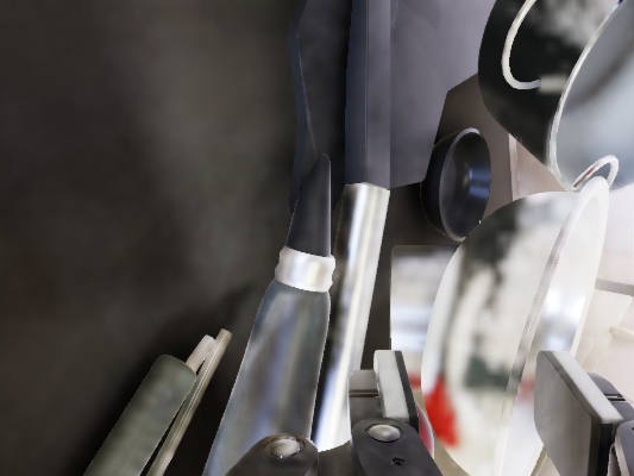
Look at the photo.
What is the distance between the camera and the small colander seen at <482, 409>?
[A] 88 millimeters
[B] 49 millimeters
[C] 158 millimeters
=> C
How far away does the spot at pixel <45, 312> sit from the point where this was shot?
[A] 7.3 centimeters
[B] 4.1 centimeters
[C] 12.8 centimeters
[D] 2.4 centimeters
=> C
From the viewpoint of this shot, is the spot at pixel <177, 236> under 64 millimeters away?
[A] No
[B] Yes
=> A
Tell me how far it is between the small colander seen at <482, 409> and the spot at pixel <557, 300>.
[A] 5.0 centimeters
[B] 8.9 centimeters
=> B
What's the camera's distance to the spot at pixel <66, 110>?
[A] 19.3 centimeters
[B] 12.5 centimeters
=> B
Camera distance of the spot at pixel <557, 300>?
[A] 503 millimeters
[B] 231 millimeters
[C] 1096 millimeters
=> B
